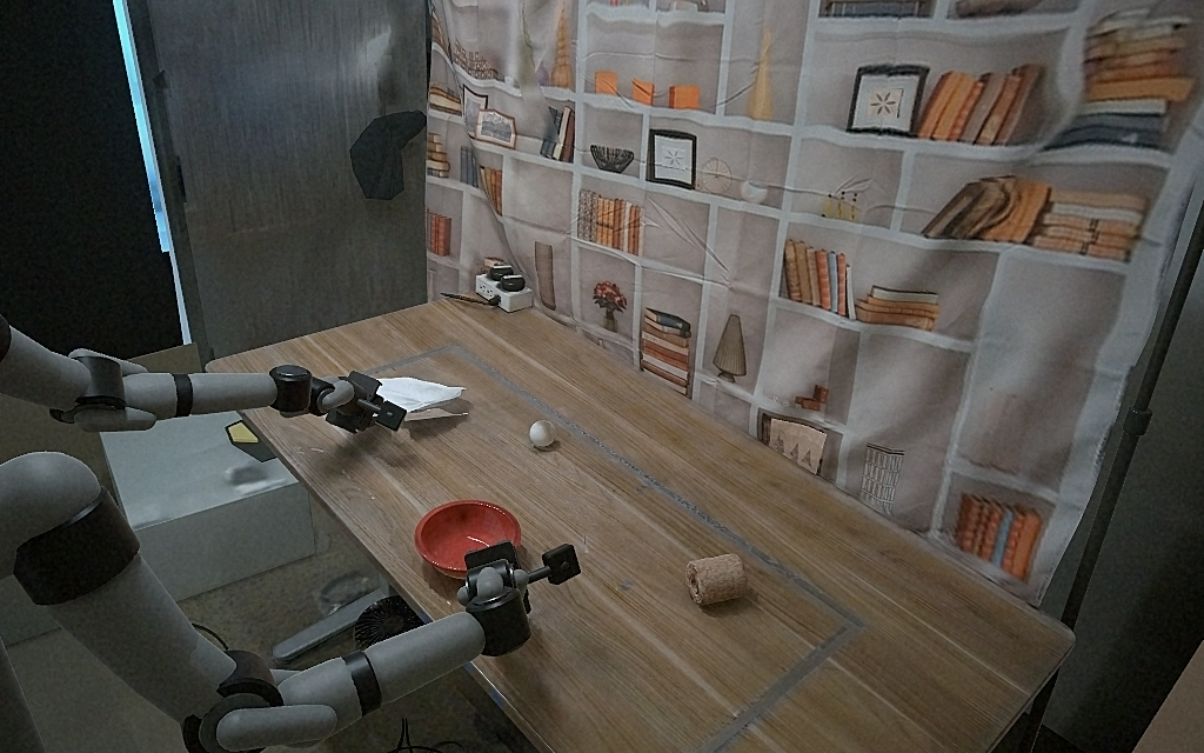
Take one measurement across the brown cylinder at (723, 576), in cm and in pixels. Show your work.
Physical size ~ 9.1 cm
Opposite edges: (686, 585), (745, 572)
Apparent size = sqrt((745 - 686)**2 + (585 - 572)**2) = 60 px
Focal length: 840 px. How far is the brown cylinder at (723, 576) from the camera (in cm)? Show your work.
Distance from the camera = focal length * physical size / apparent size = 840 * 9.1 / 60 = 127.4 cm
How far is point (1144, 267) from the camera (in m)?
1.094
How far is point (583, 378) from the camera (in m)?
1.782
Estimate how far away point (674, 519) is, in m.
1.407
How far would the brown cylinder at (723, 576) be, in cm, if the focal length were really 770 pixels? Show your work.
Distance from the camera = focal length * physical size / apparent size = 770 * 9.1 / 60 = 116.8 cm
